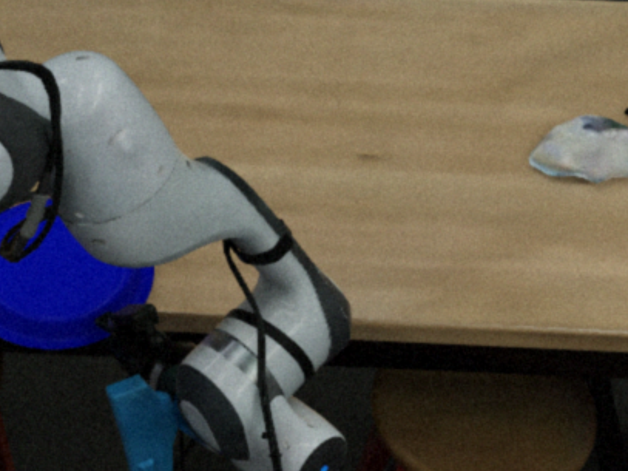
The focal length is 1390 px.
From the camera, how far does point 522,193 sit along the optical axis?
1.74m

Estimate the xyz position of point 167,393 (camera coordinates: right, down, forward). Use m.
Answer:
(-0.147, 0.157, 1.384)

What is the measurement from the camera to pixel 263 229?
120.2 cm

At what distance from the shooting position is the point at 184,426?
1373 millimetres

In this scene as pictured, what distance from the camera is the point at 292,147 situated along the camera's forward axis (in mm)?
1753

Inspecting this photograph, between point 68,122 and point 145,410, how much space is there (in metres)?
0.41

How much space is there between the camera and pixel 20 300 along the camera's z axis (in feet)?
5.00

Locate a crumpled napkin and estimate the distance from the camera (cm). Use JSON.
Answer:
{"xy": [604, 145], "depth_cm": 175.5}

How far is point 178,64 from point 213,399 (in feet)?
2.33

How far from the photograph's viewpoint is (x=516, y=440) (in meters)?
1.88

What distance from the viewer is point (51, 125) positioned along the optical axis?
1000mm

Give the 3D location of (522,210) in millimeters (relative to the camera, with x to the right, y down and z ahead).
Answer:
(254, -30, 1721)

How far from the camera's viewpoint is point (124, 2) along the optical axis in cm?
190.2

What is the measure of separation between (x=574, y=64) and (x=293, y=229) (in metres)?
0.50
